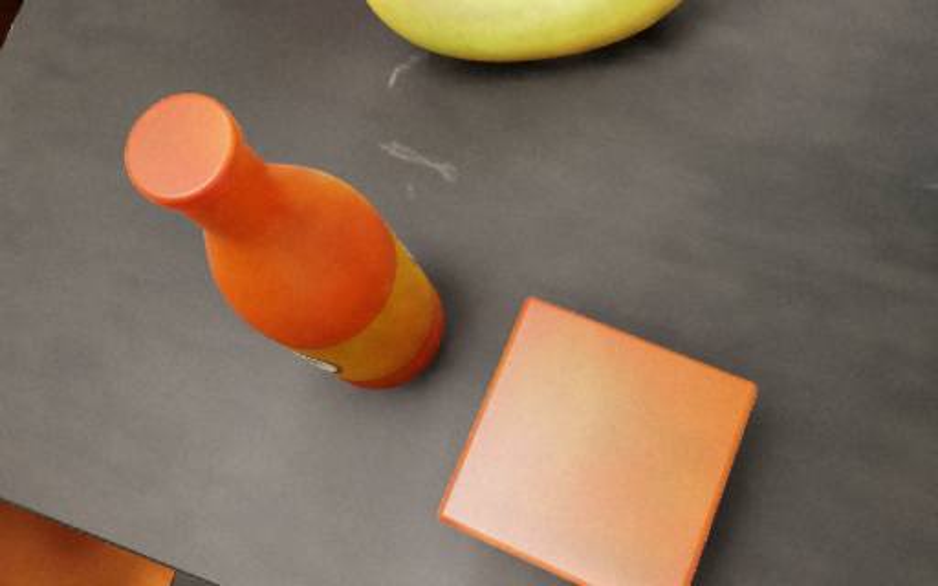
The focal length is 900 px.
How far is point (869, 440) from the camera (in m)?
0.204
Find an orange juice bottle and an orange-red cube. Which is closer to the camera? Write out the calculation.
Orange juice bottle: pixel (180, 152), depth ≈ 12.5 cm
Orange-red cube: pixel (552, 427), depth ≈ 16.9 cm
Comparison: 12.5 < 16.9
Closer: orange juice bottle
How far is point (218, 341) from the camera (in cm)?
23.6
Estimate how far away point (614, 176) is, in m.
0.230
